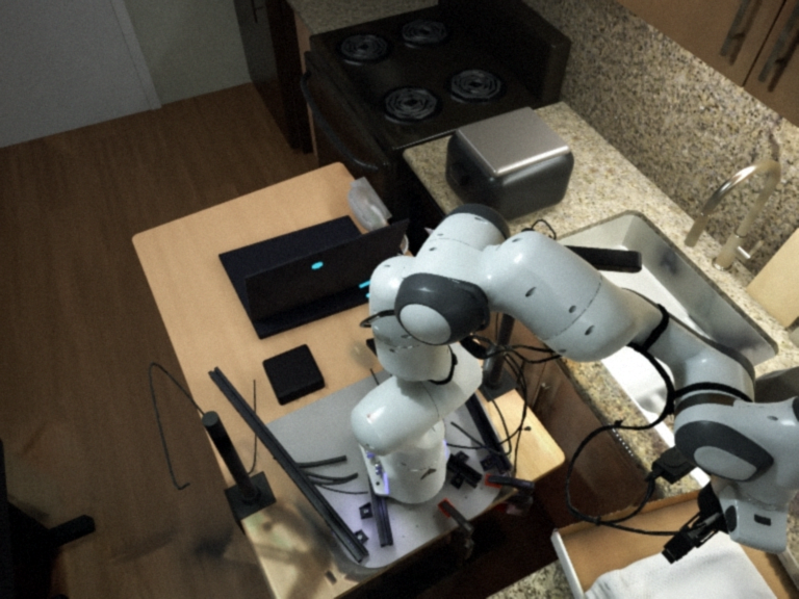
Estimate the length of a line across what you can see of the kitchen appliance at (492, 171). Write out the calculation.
True size ≈ 34.3 cm
Opposite edges: (448, 185), (570, 148)
Apparent size = √((570 - 448)² + (185 - 148)²) = 127 px
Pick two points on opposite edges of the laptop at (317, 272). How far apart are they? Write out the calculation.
True size ≈ 46.3 cm
Opposite edges: (238, 297), (399, 247)
Apparent size = √((399 - 238)² + (297 - 247)²) = 169 px
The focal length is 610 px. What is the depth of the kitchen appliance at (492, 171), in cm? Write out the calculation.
Distance = focal length × true size / apparent size = 610 × 34.3 / 127 = 164.7 cm
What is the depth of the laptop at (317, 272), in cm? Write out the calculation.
Distance = focal length × true size / apparent size = 610 × 46.3 / 169 = 167.1 cm
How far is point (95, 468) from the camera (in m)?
2.17
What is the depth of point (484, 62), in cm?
220.4
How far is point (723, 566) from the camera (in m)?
1.10
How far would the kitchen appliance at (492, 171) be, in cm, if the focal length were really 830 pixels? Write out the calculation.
Distance = focal length × true size / apparent size = 830 × 34.3 / 127 = 224.2 cm
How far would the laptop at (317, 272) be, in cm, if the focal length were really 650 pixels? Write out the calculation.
Distance = focal length × true size / apparent size = 650 × 46.3 / 169 = 178.1 cm
